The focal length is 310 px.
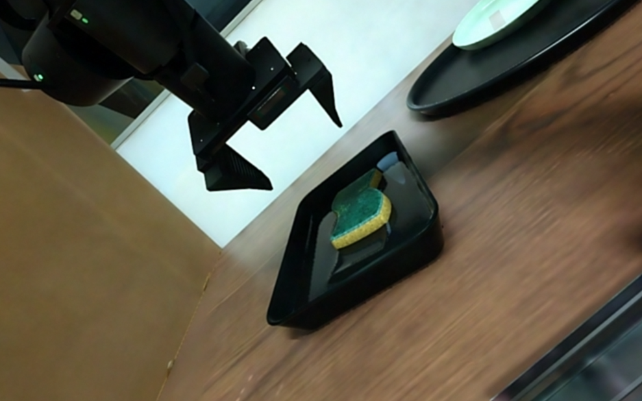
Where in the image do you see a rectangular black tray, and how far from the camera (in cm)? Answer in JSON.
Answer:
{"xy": [367, 268], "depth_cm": 23.6}

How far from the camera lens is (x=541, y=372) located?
0.421 ft

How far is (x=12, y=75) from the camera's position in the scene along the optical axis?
0.641 m

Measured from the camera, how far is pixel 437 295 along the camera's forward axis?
0.725 ft

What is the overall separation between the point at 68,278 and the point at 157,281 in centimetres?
15.3

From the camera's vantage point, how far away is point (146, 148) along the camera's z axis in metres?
0.784

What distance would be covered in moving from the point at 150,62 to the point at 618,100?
33.7 cm

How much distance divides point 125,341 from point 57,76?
385 mm

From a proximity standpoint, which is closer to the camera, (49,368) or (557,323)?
(557,323)

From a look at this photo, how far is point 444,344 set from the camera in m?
0.190

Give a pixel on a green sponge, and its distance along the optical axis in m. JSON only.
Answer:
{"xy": [370, 210], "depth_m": 0.322}

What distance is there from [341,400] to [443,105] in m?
0.373

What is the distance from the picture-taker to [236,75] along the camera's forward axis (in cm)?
22.8

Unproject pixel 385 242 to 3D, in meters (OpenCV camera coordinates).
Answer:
(0.060, 0.039, 0.287)

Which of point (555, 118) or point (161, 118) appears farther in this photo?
point (161, 118)

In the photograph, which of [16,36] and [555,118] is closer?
[16,36]

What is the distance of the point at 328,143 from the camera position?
0.849m

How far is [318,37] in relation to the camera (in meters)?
0.776

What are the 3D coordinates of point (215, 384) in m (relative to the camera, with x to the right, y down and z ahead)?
(-0.119, 0.208, 0.351)
